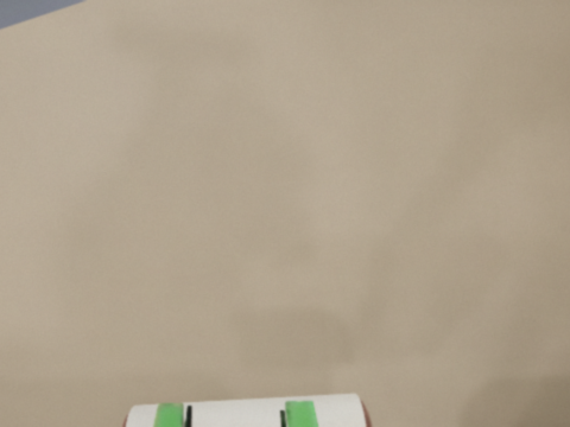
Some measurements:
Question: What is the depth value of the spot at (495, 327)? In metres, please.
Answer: roughly 0.354 metres

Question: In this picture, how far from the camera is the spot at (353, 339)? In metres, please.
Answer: roughly 0.347 metres

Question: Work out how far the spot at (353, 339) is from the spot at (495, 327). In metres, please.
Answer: roughly 0.085 metres

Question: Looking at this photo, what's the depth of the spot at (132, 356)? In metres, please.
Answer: roughly 0.336 metres

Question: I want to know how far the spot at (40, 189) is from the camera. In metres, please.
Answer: roughly 0.356 metres

